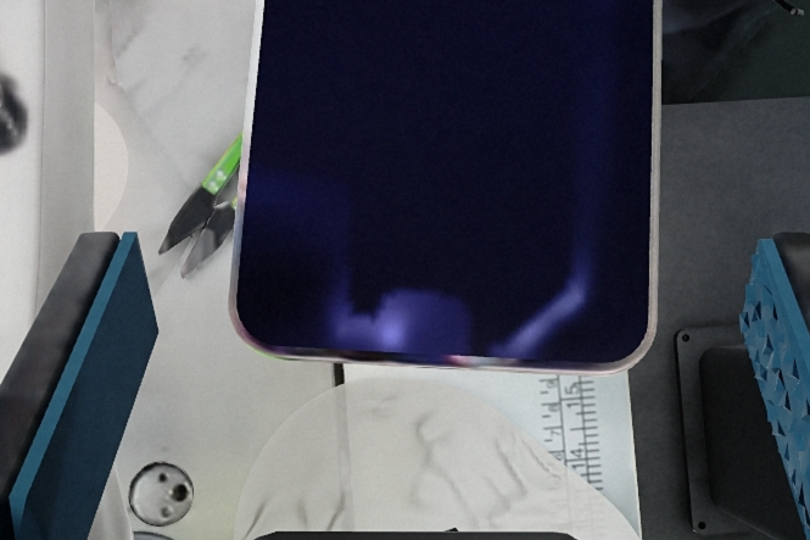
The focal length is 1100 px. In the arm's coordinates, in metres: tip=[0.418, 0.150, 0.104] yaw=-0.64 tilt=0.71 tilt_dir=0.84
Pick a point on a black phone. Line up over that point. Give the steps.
Black phone: pixel (465, 165)
Where the gripper would land: (438, 288)
Offset right in the picture ~ 0.005 m
Offset up in the picture ~ 0.023 m
Picture right, in the arm's axes = (cos(yaw), sin(yaw)) = (cos(-0.64), sin(-0.64)) = (0.802, -0.597)
Picture up, in the arm's axes = (-sin(yaw), cos(yaw)) = (0.597, 0.802)
Move = offset right * picture right + offset up * picture up = 0.005 * (0.802, -0.597) + 0.023 * (0.597, 0.802) = (0.018, 0.015) m
Goal = tip + move = (0.418, 0.150) + (0.018, 0.015) = (0.436, 0.165) m
Length of the move = sqrt(0.018**2 + 0.015**2) = 0.023 m
Lined up to begin with (within 0.02 m)? 0.023 >= 0.02, so no
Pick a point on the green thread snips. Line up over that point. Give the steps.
Green thread snips: pixel (205, 245)
Where the gripper would land: (438, 288)
Offset right in the picture ~ -0.082 m
Offset up in the picture ~ 0.028 m
Picture right, in the arm's axes = (cos(yaw), sin(yaw)) = (cos(-0.64), sin(-0.64)) = (0.802, -0.597)
Picture up, in the arm's axes = (-sin(yaw), cos(yaw)) = (0.597, 0.802)
Move = offset right * picture right + offset up * picture up = -0.082 * (0.802, -0.597) + 0.028 * (0.597, 0.802) = (-0.049, 0.071) m
Goal = tip + move = (0.418, 0.150) + (-0.049, 0.071) = (0.369, 0.221) m
Length of the move = sqrt((-0.049)**2 + 0.071**2) = 0.086 m
Lined up to begin with (within 0.02 m)? 0.086 >= 0.02, so no
